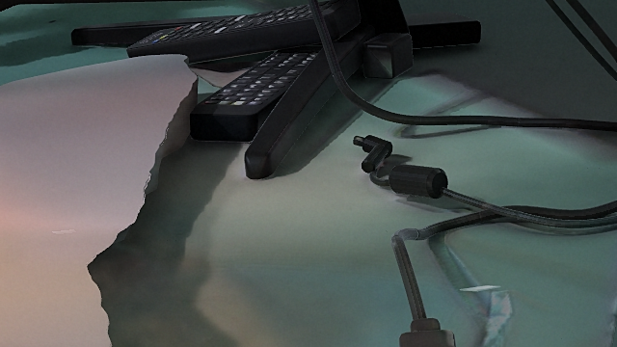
Straight-line distance, the black cable seen at (x=433, y=333) to the point at (x=11, y=179): 24.5 cm.
Out of the point at (x=398, y=117) and the black cable seen at (x=433, y=333), closest to the camera is the black cable seen at (x=433, y=333).
A straight line from the point at (x=97, y=205) to the point at (x=106, y=215) would be 1.3 cm long.
Weighing the point at (x=106, y=215) against the point at (x=93, y=93) for camera distance, the nearer is the point at (x=106, y=215).
The distance between the lens and the point at (x=260, y=134) is 72.3 cm.
The vector from the point at (x=93, y=93) to the point at (x=260, y=134) has a length of 10.8 cm.
The estimated distance from the point at (x=539, y=215) to the point at (x=398, y=117) is 15.3 cm.
